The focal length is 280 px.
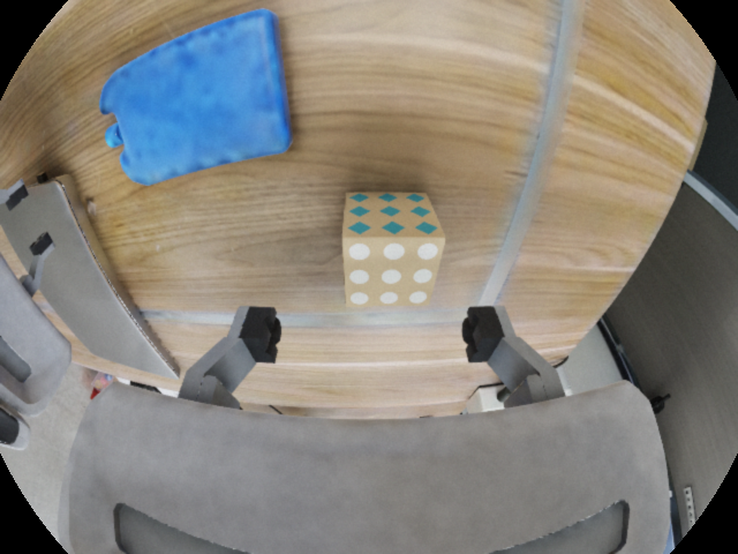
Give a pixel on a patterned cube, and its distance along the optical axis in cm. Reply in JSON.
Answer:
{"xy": [401, 251], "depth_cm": 15.3}

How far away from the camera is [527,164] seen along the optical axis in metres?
0.170

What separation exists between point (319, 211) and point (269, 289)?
99 millimetres

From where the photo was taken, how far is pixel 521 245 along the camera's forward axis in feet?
0.730

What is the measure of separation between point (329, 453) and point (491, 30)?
0.687ft

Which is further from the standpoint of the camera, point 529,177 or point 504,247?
point 504,247

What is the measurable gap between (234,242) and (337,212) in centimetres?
9.2

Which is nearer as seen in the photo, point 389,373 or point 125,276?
point 125,276

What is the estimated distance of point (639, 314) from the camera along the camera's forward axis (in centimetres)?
103.4

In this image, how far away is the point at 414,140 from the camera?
0.163 meters

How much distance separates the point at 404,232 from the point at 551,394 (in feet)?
0.352

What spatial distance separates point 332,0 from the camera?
10.0 cm

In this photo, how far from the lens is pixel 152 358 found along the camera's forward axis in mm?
319

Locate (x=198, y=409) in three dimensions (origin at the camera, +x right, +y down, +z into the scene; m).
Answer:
(-0.048, 0.037, 0.064)

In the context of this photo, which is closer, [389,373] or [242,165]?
[242,165]

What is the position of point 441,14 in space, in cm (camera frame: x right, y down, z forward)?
(4.0, -14.7, 10.5)

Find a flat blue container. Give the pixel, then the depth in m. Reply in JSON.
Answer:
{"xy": [206, 68], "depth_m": 0.105}

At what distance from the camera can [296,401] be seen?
450 mm

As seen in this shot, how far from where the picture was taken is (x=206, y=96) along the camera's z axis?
116 mm
